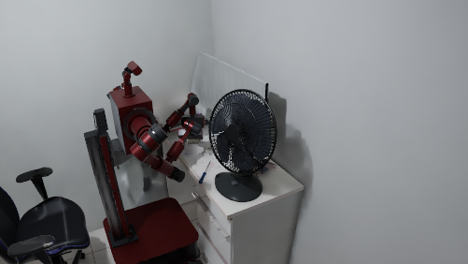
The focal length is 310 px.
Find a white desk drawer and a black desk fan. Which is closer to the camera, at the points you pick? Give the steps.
White desk drawer: pixel (207, 242), depth ~ 203.0 cm
Black desk fan: pixel (242, 114), depth ~ 143.4 cm
Depths: 143.4 < 203.0
Answer: black desk fan
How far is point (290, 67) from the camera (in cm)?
155.0
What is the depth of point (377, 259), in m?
1.32
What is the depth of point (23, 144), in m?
1.87
